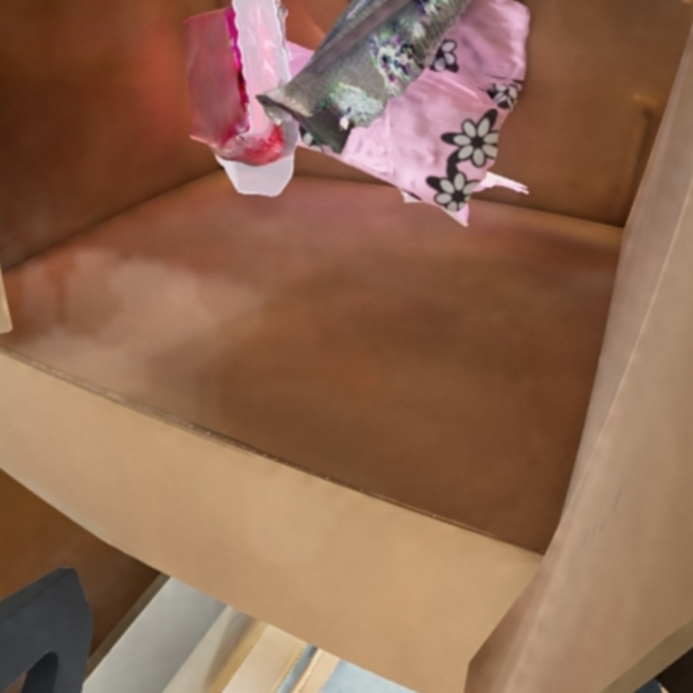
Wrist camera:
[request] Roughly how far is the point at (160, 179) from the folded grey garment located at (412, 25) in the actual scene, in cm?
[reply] 26 cm
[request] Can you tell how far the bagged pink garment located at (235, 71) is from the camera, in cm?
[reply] 43 cm
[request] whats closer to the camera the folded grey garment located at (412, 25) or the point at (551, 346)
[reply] the point at (551, 346)
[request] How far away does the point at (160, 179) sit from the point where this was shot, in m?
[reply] 0.53 m
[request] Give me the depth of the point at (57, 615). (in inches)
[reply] 3 in
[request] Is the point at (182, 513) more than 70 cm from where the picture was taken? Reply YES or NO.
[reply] NO
